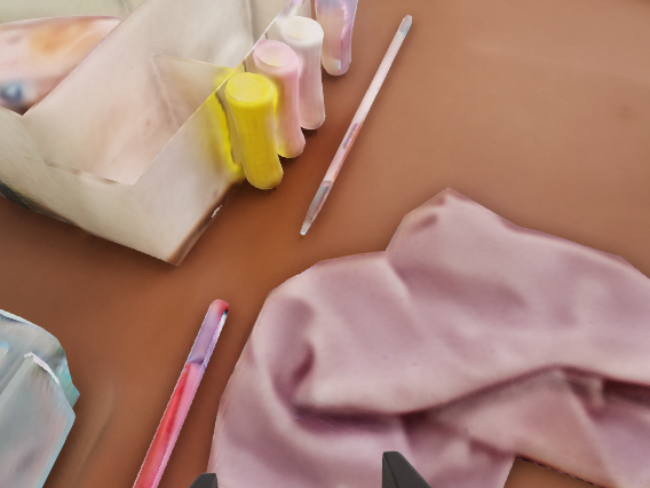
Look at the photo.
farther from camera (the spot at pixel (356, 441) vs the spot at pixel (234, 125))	spot at pixel (234, 125)
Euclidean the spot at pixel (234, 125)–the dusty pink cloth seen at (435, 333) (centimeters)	14
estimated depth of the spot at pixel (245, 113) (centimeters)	25
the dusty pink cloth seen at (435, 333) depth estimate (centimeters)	25
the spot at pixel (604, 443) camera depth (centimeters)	22
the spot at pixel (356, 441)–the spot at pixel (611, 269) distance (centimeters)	14
